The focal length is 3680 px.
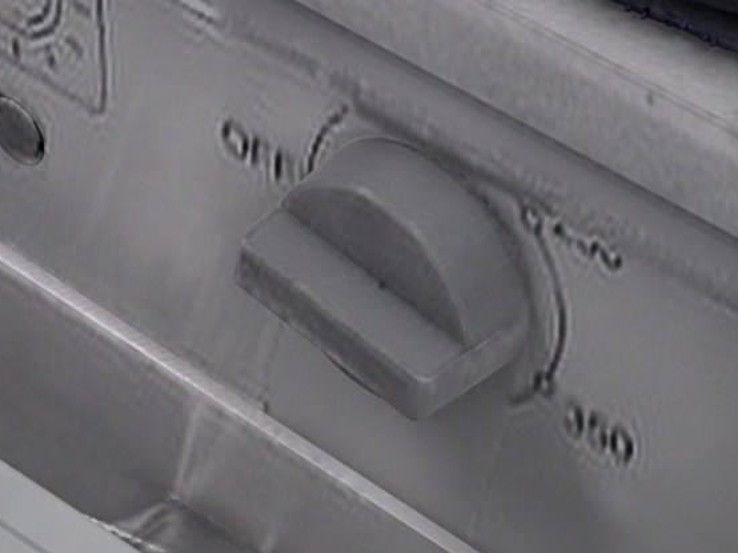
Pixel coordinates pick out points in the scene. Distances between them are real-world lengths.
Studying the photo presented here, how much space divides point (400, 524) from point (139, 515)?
6.1cm

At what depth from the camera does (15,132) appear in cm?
62.0

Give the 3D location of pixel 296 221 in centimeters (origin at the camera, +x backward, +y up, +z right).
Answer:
(-55.2, 0.8, -1.1)

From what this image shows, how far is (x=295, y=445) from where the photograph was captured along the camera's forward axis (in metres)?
0.608

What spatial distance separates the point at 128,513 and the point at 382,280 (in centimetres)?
11.1

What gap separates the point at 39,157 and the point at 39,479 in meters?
0.078

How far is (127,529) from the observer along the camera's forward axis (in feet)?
2.088

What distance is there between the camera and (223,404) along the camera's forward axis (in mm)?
615

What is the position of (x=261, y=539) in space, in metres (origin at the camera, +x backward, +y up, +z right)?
(-0.630, -0.045, -0.018)

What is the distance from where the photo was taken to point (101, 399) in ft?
2.105

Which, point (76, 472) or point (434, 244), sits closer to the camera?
point (434, 244)

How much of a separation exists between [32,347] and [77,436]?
0.019 meters

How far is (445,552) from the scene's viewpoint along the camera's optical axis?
593mm

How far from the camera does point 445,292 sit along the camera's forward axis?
1.760 ft

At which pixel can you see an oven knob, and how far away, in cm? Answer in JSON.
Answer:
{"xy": [446, 301], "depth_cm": 53.7}

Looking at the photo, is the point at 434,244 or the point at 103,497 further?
the point at 103,497

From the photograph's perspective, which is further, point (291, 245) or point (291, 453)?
point (291, 453)

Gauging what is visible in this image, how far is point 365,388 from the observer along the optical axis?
1.850 feet
